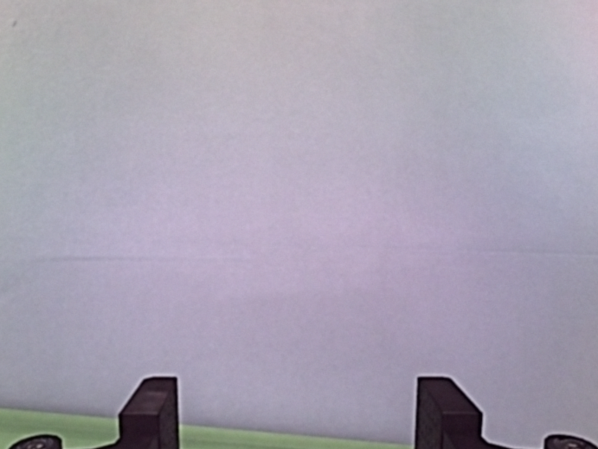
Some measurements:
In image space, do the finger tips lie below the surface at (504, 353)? Yep.
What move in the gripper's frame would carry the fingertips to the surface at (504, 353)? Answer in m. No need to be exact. Move 0.09 meters right, 0.02 meters down and 0.09 meters forward.
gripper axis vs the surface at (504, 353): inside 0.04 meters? Nope
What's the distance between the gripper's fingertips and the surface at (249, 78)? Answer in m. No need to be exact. I'd put it at 0.20 meters.
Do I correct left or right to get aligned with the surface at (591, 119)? Confirmed: right.
